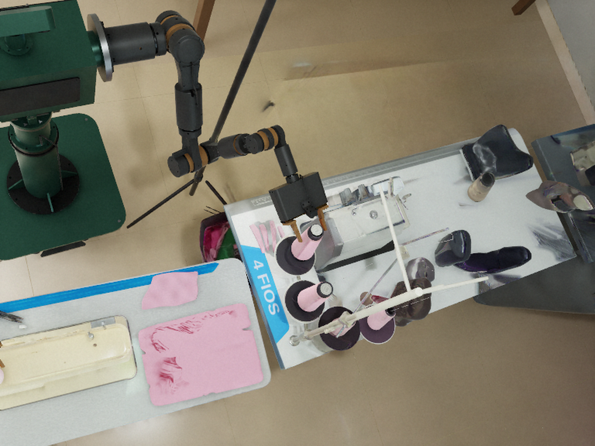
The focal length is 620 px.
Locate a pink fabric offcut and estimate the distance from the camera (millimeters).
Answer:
(186, 285), 1854 millimeters

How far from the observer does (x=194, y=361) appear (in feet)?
5.875

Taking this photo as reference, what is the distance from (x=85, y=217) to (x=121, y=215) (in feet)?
0.420

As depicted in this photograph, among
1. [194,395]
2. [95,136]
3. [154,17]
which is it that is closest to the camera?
[194,395]

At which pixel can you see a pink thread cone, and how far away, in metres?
[302, 255], 1.762 metres

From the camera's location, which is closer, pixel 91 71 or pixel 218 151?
pixel 91 71

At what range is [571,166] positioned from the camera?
241.7 cm

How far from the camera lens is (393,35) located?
131.10 inches

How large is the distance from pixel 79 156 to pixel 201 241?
611 millimetres

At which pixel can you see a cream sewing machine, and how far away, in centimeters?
[70,368], 149.8 centimeters

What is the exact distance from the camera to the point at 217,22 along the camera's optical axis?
3.025 meters

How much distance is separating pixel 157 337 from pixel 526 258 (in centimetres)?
119.1

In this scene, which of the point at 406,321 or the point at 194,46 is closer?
the point at 194,46

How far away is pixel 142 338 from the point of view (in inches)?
69.56

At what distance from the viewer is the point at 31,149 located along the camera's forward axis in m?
1.881

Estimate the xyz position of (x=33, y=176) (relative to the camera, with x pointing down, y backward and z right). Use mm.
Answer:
(-154, -2083, -883)

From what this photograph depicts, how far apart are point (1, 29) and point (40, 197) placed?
1136 mm

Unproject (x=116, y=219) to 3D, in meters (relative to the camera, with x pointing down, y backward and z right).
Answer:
(-0.013, -2.349, -0.683)

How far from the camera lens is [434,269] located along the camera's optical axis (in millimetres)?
2019

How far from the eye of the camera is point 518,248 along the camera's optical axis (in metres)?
2.036
